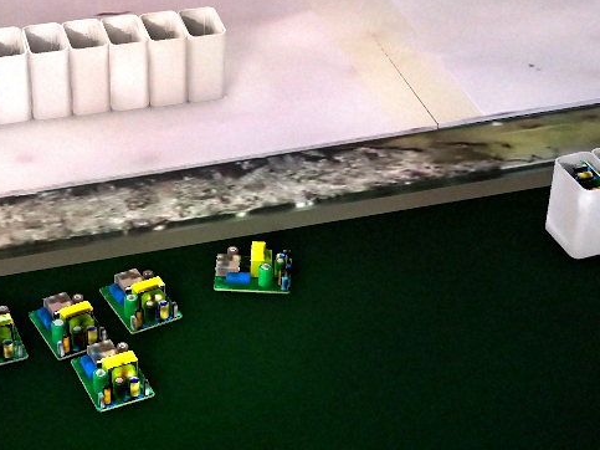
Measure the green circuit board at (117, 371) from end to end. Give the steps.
True span ≈ 3.0 cm
Edges: (85, 388), (137, 362)
Span in the image = sqrt((137 - 85)^2 + (388 - 362)^2) = 58 px
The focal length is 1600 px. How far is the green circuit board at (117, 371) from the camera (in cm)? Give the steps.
Depth = focal length * true span / span in the image = 1600 * 3.0 / 58 = 82.8 cm
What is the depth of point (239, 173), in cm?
94.9
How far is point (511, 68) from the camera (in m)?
1.046
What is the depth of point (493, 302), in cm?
88.3
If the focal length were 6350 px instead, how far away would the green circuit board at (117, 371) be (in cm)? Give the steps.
Depth = focal length * true span / span in the image = 6350 * 3.0 / 58 = 328.4 cm
